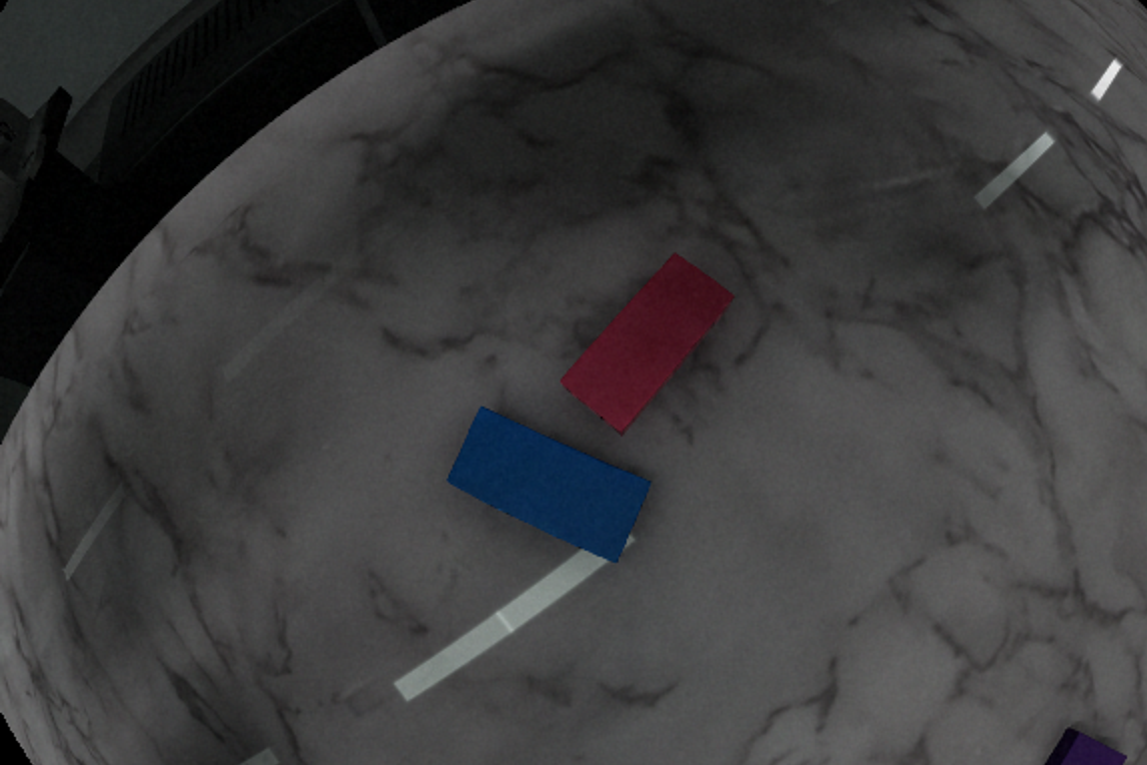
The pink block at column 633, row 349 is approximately 2.0 cm in width.
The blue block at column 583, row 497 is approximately 2.0 cm in width.
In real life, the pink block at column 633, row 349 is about 4.3 cm long.
